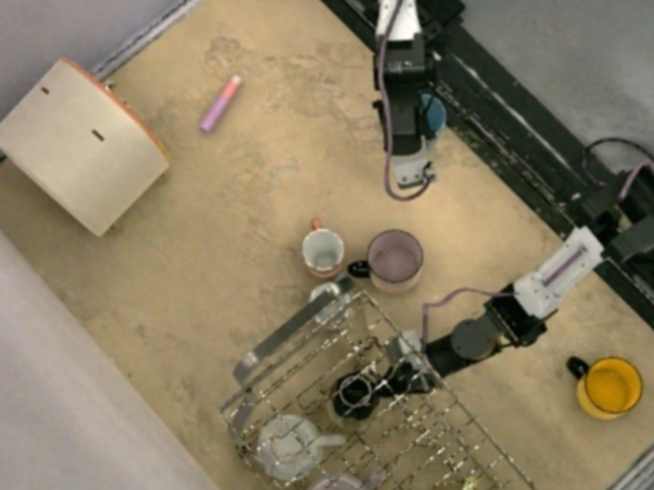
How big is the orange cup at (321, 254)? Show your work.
Physical size ~ 7.6 cm
Edge pixels: (314, 273), (331, 231)
Apparent size = sqrt((331 - 314)**2 + (273 - 231)**2) = 45 px
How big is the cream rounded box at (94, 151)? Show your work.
Physical size ~ 23.8 cm
Edge pixels: (29, 90), (141, 195)
Apparent size = sqrt((141 - 29)**2 + (195 - 90)**2) = 154 px
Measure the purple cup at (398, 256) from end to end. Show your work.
Physical size ~ 10.2 cm
Edge pixels: (373, 283), (416, 238)
Apparent size = sqrt((416 - 373)**2 + (283 - 238)**2) = 62 px
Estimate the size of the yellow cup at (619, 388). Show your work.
Physical size ~ 9.8 cm
Edge pixels: (577, 387), (642, 389)
Apparent size = sqrt((642 - 577)**2 + (389 - 387)**2) = 65 px
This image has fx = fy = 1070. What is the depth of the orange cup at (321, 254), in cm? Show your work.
Depth = focal length * physical size / apparent size = 1070 * 7.6 / 45 = 180.7 cm
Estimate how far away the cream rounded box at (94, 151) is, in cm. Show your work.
Depth = focal length * physical size / apparent size = 1070 * 23.8 / 154 = 165.4 cm
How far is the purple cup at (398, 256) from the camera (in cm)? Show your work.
Depth = focal length * physical size / apparent size = 1070 * 10.2 / 62 = 176.0 cm
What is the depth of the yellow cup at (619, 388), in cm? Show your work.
Depth = focal length * physical size / apparent size = 1070 * 9.8 / 65 = 161.3 cm
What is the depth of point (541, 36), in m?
1.907
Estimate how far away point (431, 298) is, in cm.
178.9
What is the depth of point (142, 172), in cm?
170.5
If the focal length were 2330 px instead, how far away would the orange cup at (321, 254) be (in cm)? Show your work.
Depth = focal length * physical size / apparent size = 2330 * 7.6 / 45 = 393.5 cm
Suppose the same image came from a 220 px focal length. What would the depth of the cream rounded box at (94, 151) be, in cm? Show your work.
Depth = focal length * physical size / apparent size = 220 * 23.8 / 154 = 34.0 cm
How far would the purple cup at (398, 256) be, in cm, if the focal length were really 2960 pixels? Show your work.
Depth = focal length * physical size / apparent size = 2960 * 10.2 / 62 = 487.0 cm
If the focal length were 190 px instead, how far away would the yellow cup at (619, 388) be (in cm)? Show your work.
Depth = focal length * physical size / apparent size = 190 * 9.8 / 65 = 28.6 cm
